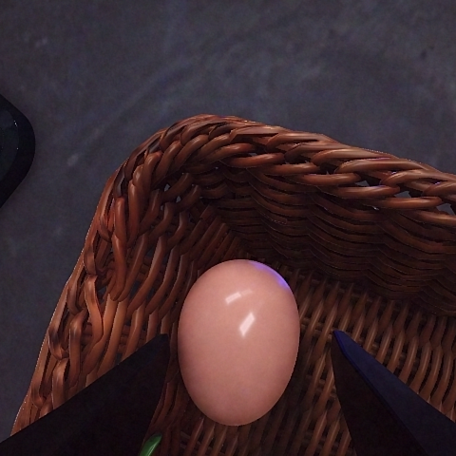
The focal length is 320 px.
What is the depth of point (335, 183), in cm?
8.8
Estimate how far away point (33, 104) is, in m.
0.188
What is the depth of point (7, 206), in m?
0.182
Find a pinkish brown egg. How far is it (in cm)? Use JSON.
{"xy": [217, 361], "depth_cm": 9.5}
